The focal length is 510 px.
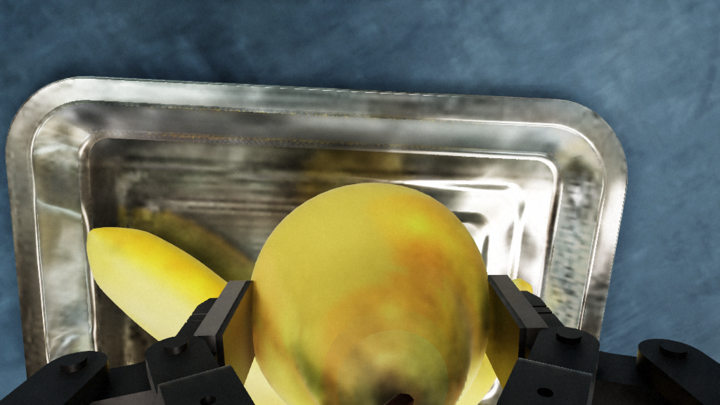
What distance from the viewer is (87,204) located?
23.0 cm

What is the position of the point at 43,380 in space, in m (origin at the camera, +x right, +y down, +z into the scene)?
(-0.059, 0.033, 0.096)

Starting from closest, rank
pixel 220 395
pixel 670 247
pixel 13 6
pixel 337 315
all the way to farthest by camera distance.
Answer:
pixel 220 395 → pixel 337 315 → pixel 13 6 → pixel 670 247

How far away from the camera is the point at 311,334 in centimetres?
11.0

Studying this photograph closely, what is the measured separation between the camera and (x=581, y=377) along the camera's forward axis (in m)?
0.084

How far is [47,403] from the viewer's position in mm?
89

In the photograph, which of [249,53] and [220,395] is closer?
[220,395]

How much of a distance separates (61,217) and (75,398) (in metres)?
0.155

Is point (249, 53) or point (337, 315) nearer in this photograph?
point (337, 315)

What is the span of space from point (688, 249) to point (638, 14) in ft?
0.357

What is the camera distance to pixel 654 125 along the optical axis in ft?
0.742

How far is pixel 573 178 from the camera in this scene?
0.736 ft

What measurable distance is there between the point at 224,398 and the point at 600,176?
18.6 cm

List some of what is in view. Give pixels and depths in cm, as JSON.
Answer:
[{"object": "yellow pear", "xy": [387, 290], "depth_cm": 10.7}]

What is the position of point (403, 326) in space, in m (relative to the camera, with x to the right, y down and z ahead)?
(0.008, 0.024, 0.100)

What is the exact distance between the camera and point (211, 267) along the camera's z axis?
0.237 m

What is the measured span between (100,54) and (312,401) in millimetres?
174

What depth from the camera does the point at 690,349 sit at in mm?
102
